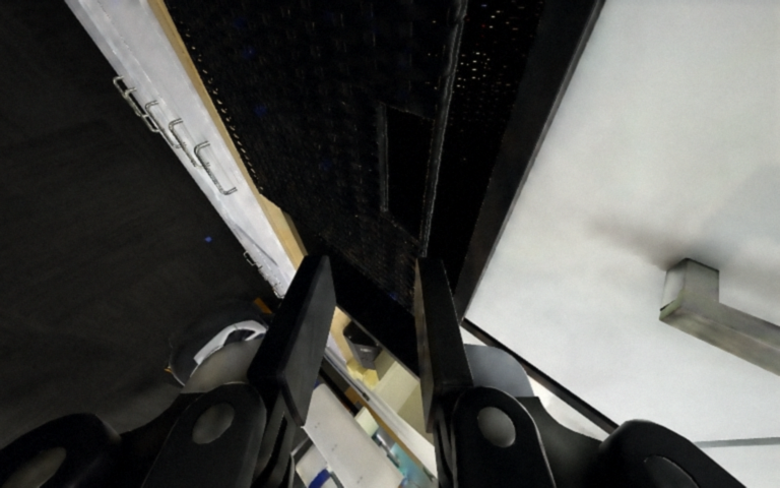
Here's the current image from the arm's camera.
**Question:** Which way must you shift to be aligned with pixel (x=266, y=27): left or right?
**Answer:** Left

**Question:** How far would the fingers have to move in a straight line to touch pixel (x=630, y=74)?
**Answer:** 11.6 cm

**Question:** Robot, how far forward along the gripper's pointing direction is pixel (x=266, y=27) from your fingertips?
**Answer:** 15.7 cm

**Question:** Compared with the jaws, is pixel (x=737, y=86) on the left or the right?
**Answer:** Right

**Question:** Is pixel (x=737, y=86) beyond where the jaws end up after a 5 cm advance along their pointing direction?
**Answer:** No

